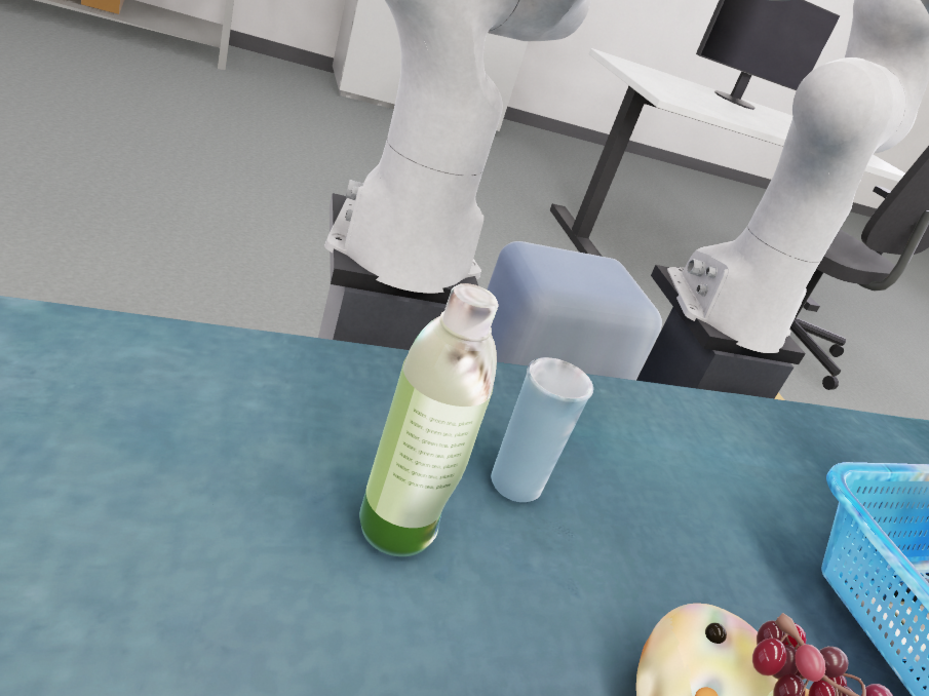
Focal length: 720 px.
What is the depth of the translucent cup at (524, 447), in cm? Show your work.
Physical size ≈ 12.4 cm
Edges: (500, 494), (568, 363)
Size in pixels = sqrt((568 - 500)^2 + (494 - 363)^2) = 148 px
Depth = focal length * physical size / size in pixels = 720 * 12.4 / 148 = 60.3 cm
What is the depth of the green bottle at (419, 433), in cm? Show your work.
Physical size ≈ 6.0 cm
Edges: (386, 422), (472, 451)
Size in pixels = sqrt((472 - 386)^2 + (451 - 422)^2) = 91 px
Depth = focal length * physical size / size in pixels = 720 * 6.0 / 91 = 47.5 cm
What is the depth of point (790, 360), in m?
1.047
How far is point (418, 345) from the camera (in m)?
0.442
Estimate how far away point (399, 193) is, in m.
0.769
